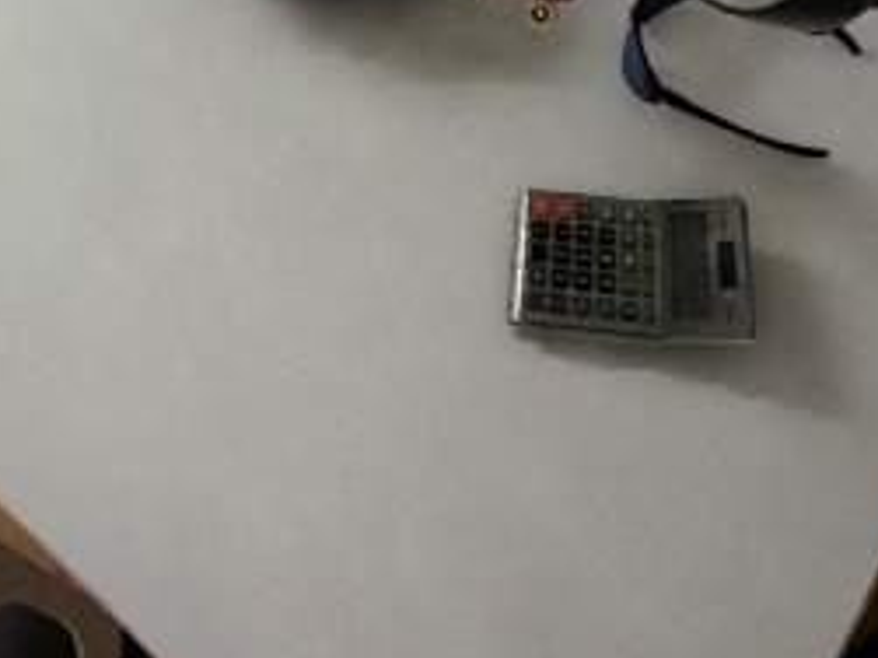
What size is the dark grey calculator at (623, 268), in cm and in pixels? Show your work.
Real size ≈ 14.5 cm
Endpoints: (511, 264), (751, 273)
Apparent size = √((751 - 511)² + (273 - 264)²) = 240 px
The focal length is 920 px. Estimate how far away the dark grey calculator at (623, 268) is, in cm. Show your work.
Depth = focal length × real size / apparent size = 920 × 14.5 / 240 = 55.6 cm
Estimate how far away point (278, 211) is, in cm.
62.3
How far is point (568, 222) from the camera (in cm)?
59.9
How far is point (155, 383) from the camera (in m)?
0.56
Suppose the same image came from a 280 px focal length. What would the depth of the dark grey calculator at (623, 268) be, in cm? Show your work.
Depth = focal length × real size / apparent size = 280 × 14.5 / 240 = 16.9 cm
